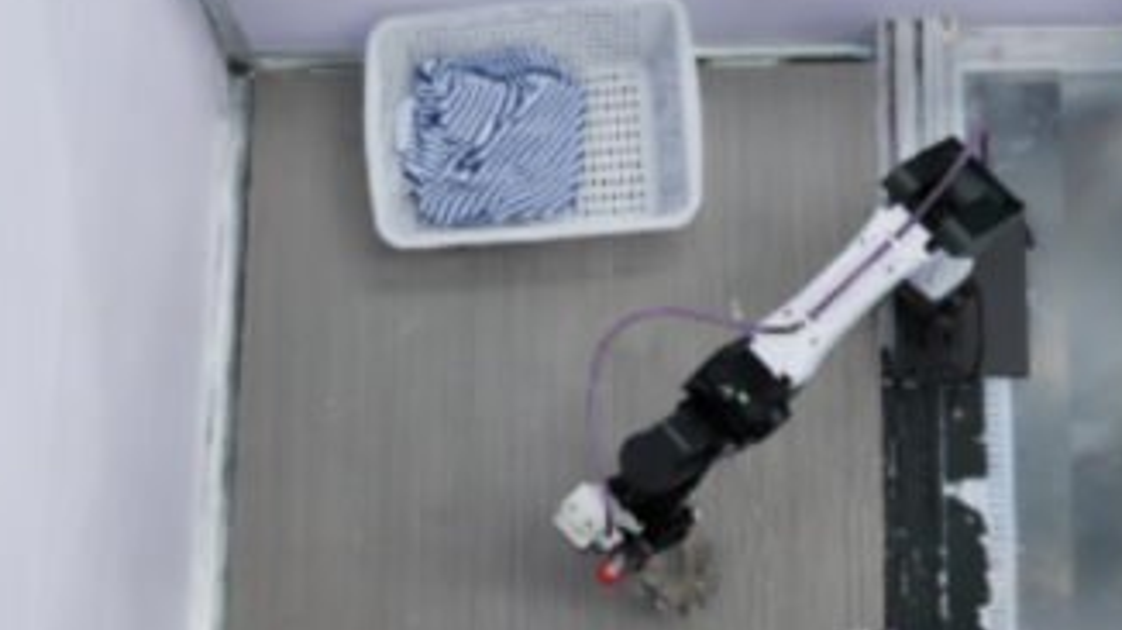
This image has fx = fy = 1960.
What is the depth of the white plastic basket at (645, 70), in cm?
208.9
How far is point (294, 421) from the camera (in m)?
2.192
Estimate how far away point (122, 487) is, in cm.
187.9
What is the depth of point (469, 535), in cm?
213.3
